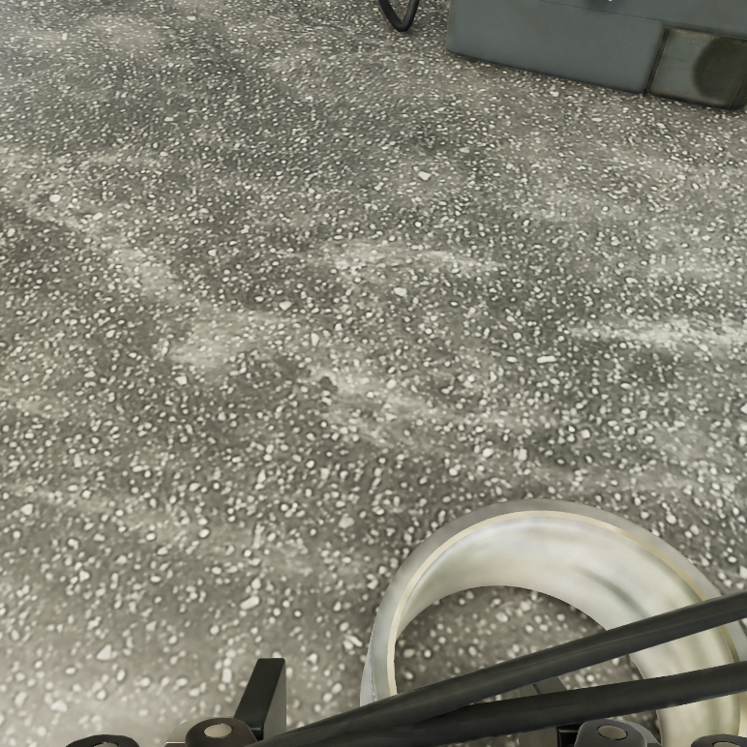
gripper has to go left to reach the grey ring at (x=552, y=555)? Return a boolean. false
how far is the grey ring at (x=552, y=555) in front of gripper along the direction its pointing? 2.6 cm
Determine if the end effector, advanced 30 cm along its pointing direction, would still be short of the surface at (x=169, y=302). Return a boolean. false
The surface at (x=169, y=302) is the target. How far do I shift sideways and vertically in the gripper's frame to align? 8.7 cm to the left; 10.9 cm up
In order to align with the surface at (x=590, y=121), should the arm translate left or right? right
